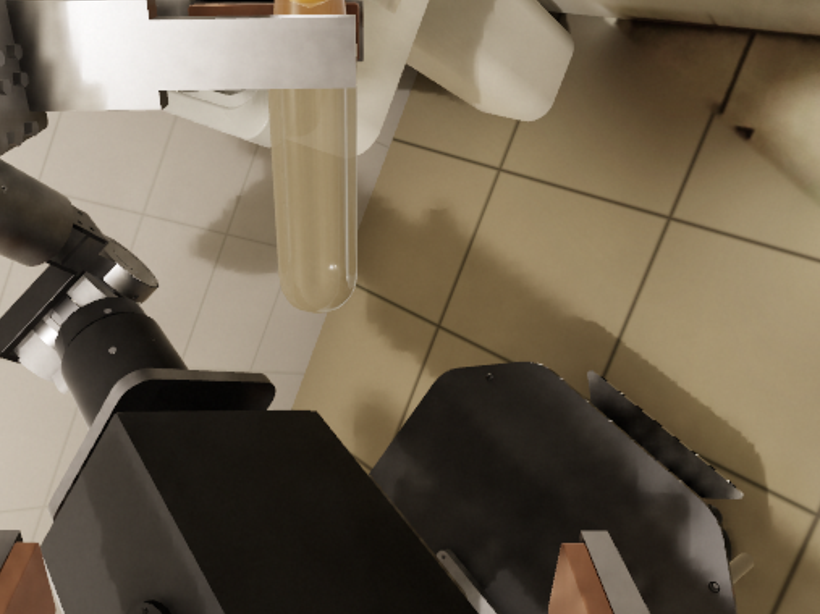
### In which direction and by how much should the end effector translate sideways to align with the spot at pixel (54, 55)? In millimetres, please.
It comes to 61 mm to the left.

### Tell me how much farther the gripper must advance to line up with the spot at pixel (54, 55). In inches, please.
It's 3.8 in.

